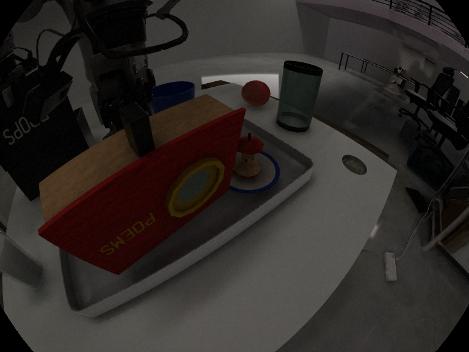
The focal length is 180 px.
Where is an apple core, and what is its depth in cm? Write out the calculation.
Location: (242, 168)
Opposite edges: (245, 177), (253, 135)
Size in pixels = √((253 − 245)² + (177 − 135)²) = 43 px
Real size ≈ 6.0 cm
Depth = focal length × real size ÷ size in pixels = 180 × 6.0 ÷ 43 = 25.1 cm
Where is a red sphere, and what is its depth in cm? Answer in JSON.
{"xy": [260, 97], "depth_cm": 42.8}
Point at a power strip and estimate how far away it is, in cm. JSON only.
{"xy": [390, 256], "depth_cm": 81.5}
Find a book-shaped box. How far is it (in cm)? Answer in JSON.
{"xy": [149, 165], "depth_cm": 9.9}
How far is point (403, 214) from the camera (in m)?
1.06
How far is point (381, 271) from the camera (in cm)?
78.3
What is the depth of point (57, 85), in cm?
11.0
